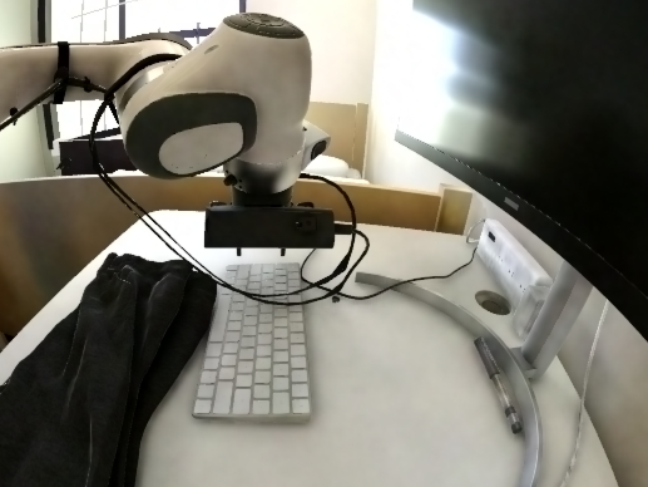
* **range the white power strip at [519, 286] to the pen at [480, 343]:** 15 centimetres
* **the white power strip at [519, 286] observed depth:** 48 centimetres
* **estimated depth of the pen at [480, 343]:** 39 centimetres
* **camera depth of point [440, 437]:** 28 centimetres
